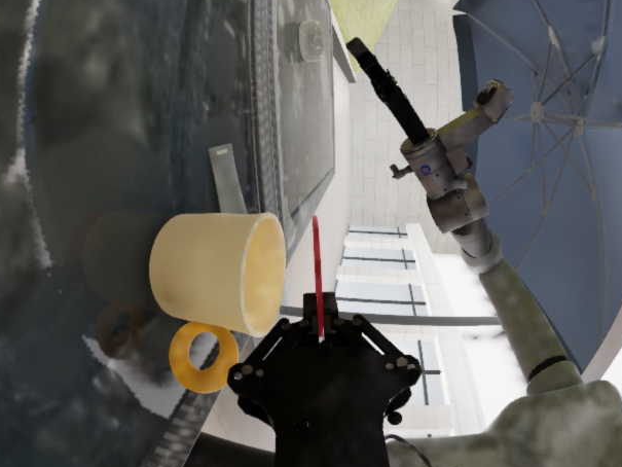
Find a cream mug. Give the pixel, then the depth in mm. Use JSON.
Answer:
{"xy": [236, 281], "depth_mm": 161}

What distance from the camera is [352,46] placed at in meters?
0.250

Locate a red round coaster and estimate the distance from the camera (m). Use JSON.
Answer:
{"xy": [321, 327], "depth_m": 0.170}

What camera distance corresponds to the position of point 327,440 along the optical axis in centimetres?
8.7

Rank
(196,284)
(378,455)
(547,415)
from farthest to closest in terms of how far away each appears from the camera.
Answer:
(547,415) → (196,284) → (378,455)

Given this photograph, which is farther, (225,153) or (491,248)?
(491,248)

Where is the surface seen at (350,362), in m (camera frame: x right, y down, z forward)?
(0.018, 0.060, 0.121)

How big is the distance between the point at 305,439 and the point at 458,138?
13.88 inches

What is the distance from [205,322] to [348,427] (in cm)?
12.9

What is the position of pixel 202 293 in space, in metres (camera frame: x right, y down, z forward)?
(-0.070, 0.038, 0.168)

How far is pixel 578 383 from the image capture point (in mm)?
239

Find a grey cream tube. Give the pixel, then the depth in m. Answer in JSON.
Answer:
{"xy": [227, 170], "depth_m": 0.280}

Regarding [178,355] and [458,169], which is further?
[458,169]

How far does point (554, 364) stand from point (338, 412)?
0.439 metres

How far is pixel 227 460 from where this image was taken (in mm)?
234

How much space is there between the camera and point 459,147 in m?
0.314

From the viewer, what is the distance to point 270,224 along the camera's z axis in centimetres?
22.5

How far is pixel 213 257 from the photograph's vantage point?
16.8cm

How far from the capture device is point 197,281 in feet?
0.549

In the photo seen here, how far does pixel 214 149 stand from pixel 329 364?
0.227 m

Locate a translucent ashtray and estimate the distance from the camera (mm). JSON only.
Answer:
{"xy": [311, 39], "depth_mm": 511}
